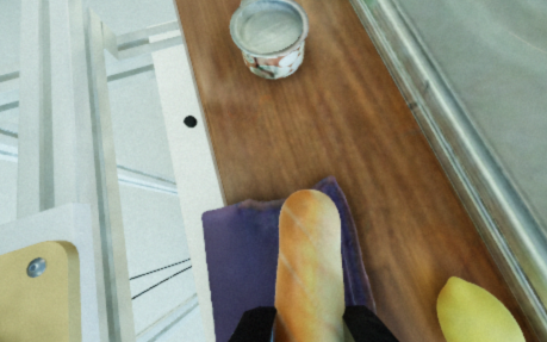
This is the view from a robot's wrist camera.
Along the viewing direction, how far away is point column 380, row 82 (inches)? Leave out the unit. 7.7
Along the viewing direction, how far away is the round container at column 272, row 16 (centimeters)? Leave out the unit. 19.5
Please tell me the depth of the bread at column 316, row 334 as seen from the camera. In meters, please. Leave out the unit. 0.099
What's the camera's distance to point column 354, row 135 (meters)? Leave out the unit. 0.188
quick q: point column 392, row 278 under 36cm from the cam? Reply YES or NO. YES
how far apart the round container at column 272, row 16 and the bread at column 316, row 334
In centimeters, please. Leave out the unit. 22.8
